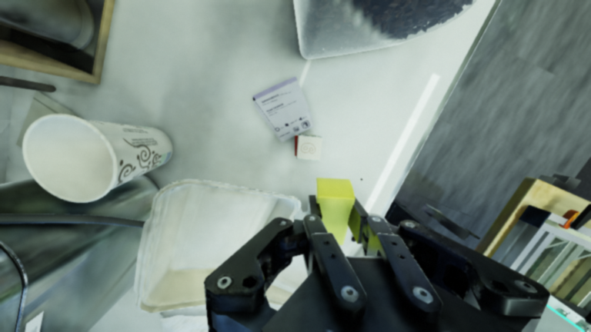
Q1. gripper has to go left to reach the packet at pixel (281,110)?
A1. yes

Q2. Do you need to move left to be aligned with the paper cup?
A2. yes

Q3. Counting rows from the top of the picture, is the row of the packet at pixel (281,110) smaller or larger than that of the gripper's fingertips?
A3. smaller

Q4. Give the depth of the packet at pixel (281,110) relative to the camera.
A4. roughly 28.2 centimeters

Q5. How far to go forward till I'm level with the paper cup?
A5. roughly 7.0 centimeters

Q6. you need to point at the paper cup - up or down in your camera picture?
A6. up

